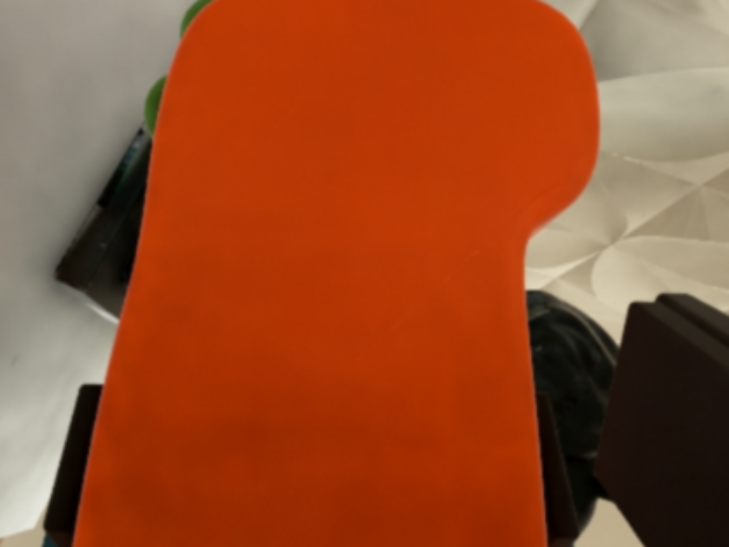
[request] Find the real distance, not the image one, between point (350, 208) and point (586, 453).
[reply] About 27.6 cm
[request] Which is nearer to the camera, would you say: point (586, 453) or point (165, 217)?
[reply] Point (165, 217)
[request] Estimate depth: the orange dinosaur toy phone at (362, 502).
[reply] About 8.6 cm
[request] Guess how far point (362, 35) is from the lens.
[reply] About 10.2 cm
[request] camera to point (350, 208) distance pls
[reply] About 9.5 cm
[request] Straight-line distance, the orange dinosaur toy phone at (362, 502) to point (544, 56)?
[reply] About 7.2 cm
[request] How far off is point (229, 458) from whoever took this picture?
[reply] About 8.5 cm
